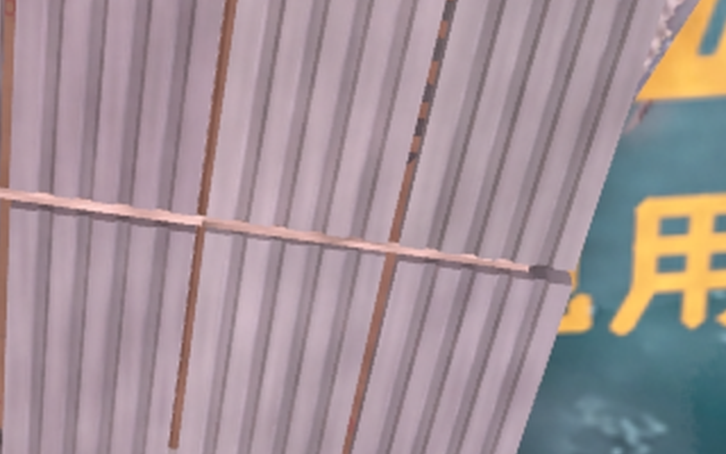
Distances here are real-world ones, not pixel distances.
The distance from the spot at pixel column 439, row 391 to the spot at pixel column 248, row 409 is 0.054 metres.
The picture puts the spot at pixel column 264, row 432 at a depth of 0.398 metres.
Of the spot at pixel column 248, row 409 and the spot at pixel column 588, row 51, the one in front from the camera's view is the spot at pixel column 588, row 51.
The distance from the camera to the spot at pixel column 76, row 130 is 0.341 metres.
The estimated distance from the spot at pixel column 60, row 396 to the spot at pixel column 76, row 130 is 0.087 metres.
